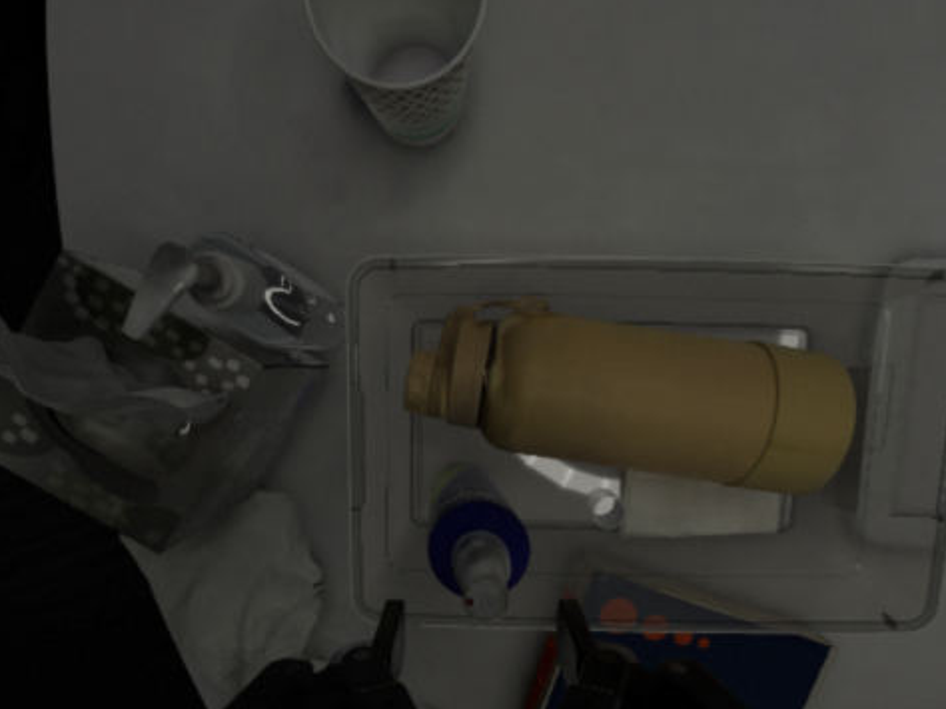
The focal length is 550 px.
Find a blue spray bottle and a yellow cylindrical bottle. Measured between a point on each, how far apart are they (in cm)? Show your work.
Blue spray bottle: at (479, 508), depth ≈ 27.1 cm
Yellow cylindrical bottle: at (745, 442), depth ≈ 31.6 cm
Offset across the image ≈ 15.5 cm
Depth offset = 31.6 - 27.1 = 4.5 cm
Total distance = sqrt(offset across the image^2 + depth offset^2) = sqrt(15.5^2 + 4.5^2) = 16.1 cm
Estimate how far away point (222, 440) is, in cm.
28.0
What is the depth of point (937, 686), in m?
0.436
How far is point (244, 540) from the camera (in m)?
0.394
